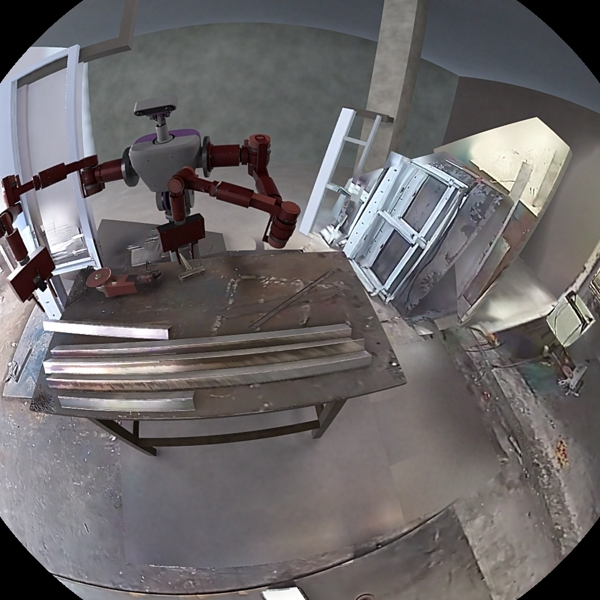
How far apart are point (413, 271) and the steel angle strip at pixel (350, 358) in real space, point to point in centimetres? Roughly 142.3 cm.
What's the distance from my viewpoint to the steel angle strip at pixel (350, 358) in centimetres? About 68.2 cm from the camera.
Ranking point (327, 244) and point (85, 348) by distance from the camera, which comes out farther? Point (327, 244) is further.
